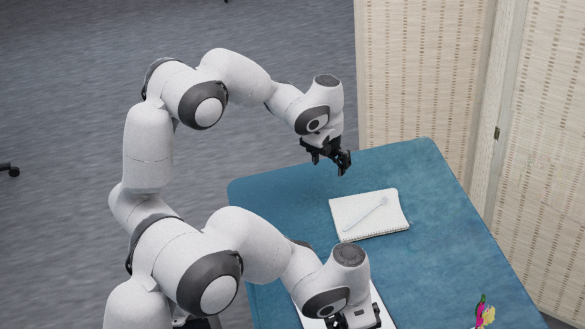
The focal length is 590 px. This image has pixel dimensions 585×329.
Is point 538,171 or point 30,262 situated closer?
point 538,171

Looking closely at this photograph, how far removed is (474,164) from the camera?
2.578m

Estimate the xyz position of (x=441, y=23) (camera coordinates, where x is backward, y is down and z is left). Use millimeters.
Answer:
(-2168, -524, -551)

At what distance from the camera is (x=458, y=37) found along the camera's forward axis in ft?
7.220

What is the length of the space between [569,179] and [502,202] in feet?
0.911

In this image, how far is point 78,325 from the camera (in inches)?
97.85

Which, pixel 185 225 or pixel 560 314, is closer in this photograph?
pixel 185 225

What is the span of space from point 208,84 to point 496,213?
1.292 m

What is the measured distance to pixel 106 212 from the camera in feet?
9.677

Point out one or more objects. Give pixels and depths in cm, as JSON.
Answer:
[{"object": "long slim rod", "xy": [351, 224], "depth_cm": 175.0}, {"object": "white spiral notebook", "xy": [376, 226], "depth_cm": 174.2}]

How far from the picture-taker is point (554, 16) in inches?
59.76

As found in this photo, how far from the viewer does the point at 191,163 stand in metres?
3.153

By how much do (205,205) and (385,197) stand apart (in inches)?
52.40

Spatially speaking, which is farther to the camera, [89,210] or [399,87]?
[89,210]

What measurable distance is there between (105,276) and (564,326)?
194.4cm

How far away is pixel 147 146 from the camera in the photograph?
1237 mm

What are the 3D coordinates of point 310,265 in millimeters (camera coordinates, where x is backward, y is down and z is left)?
(-1247, 216, -37)

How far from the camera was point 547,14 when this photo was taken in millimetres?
1525
